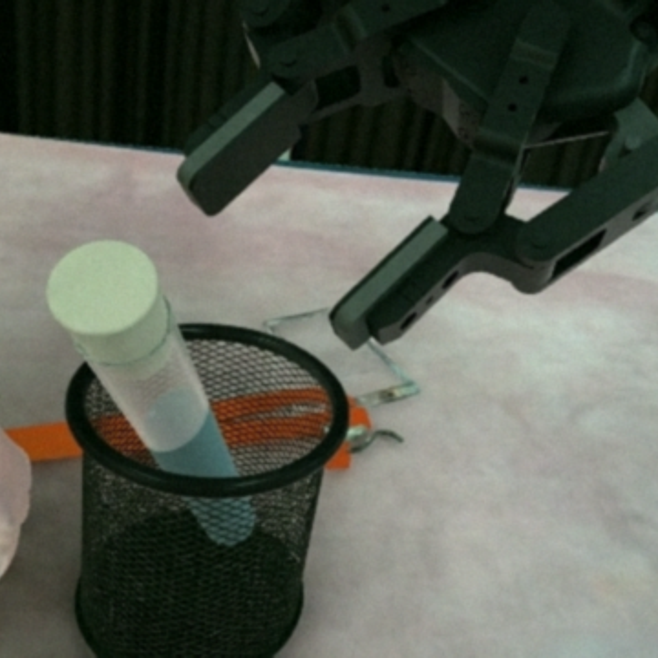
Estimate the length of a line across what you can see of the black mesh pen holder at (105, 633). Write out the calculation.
Real size ≈ 7.5 cm
Edges: (82, 490), (319, 490)
Size in the image = 319 - 82 = 237 px
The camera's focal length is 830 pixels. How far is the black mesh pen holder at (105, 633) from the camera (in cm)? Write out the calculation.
Depth = focal length × real size / size in the image = 830 × 7.5 / 237 = 26.3 cm
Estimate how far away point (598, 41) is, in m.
0.231
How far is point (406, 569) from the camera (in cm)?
35.4
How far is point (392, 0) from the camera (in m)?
0.229
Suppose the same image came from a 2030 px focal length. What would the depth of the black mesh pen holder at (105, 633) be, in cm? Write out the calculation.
Depth = focal length × real size / size in the image = 2030 × 7.5 / 237 = 64.2 cm
